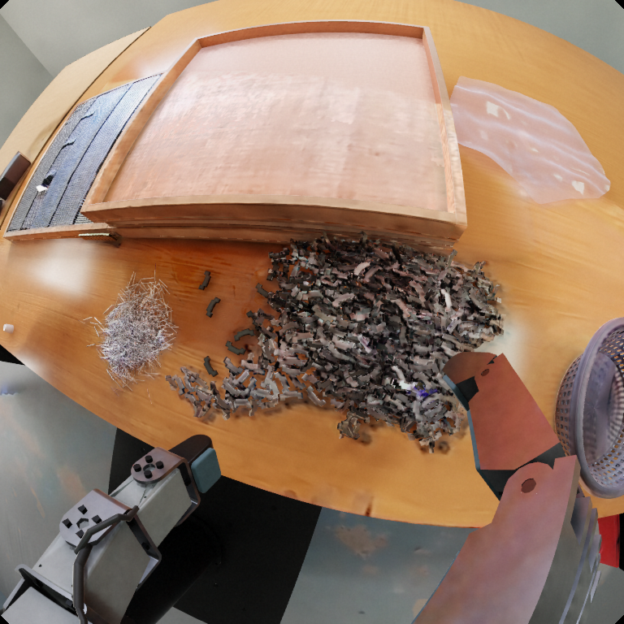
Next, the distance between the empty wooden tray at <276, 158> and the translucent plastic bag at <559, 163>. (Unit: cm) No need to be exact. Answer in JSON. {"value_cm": 40}
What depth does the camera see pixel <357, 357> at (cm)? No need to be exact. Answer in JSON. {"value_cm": 23}
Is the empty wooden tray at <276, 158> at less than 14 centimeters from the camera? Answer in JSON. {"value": false}
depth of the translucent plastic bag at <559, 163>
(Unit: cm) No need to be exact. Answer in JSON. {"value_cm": 29}
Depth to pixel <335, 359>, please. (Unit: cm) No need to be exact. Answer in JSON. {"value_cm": 26}
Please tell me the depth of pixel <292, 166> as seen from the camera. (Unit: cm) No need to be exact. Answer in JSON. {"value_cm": 26}
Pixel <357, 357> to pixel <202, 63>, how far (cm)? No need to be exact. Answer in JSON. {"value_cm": 50}
